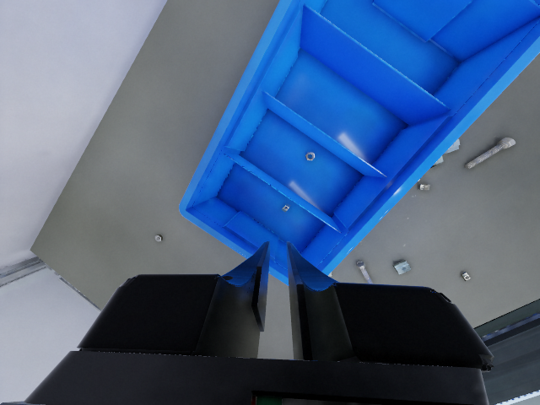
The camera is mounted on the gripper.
The depth of the silver screw seen at [499, 146] is 8.1 inches.
Seen from the camera, pixel [110, 392] lies at a depth of 0.8 inches.
Relative to the camera, pixel [405, 267] sits at a depth of 10.2 inches.
The z-distance from the camera to pixel [496, 278] is 10.0 inches.
The real-world distance between pixel [277, 82] and pixel [537, 337] is approximately 22.3 inches.
Between the silver screw seen at [499, 146] and pixel [110, 392], the distance is 14.9 inches.
